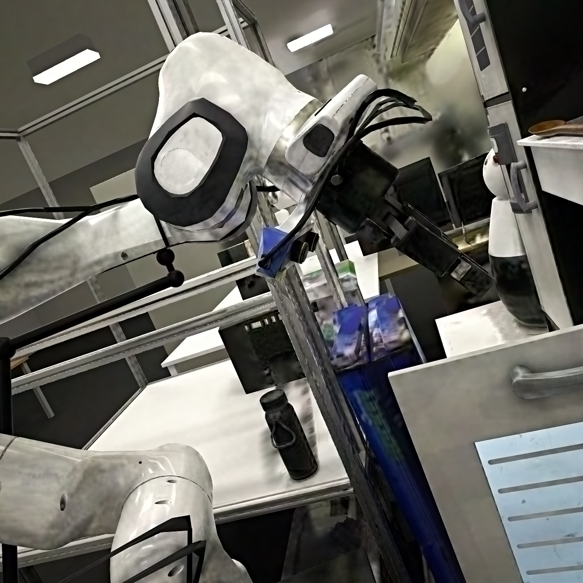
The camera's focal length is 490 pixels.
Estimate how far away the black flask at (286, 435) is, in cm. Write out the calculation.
Actual size ≈ 24.7 cm
Opposite edges: (268, 391), (304, 478)
Size in the image = √((304 - 268)² + (478 - 391)²) = 94 px
Depth = focal length × actual size / size in the image = 490 × 24.7 / 94 = 128.8 cm
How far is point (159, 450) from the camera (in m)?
0.652
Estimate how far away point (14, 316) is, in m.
0.491
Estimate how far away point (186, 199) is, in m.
0.424
